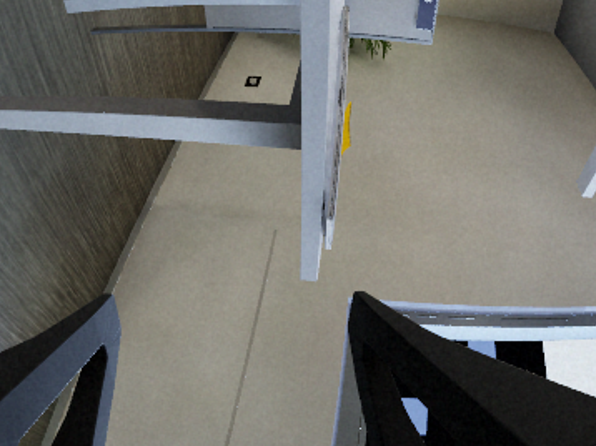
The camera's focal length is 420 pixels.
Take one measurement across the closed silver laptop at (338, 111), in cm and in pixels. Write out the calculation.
Real size: about 34.9 cm
Opposite edges: (326, 247), (348, 6)
Apparent size = sqrt((348 - 326)^2 + (247 - 6)^2) = 242 px
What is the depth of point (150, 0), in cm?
113.1
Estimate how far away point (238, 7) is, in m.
1.200
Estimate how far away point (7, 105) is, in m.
0.729
